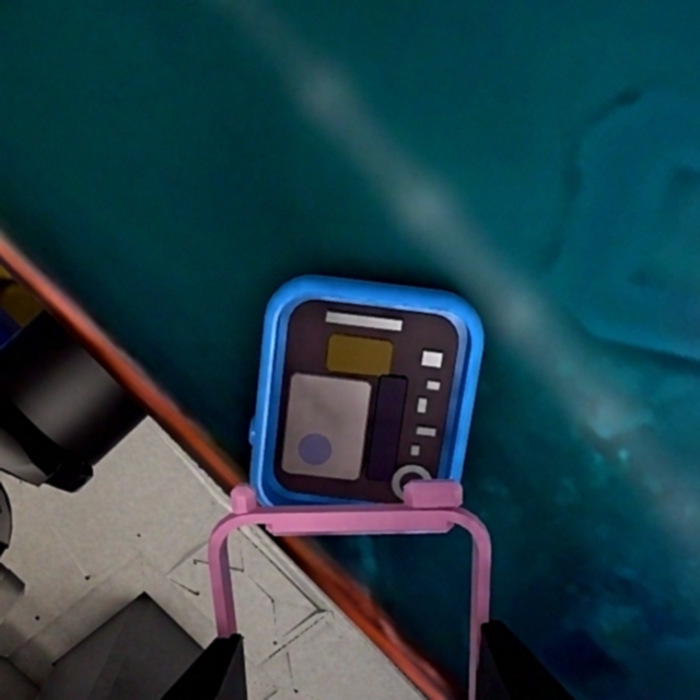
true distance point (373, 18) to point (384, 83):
1.1 cm
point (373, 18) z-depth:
13.8 cm
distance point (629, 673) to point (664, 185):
10.1 cm
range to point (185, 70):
14.1 cm
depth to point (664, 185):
14.5 cm
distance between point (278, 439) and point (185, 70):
6.8 cm
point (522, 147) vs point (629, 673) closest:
point (522, 147)
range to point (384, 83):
14.1 cm
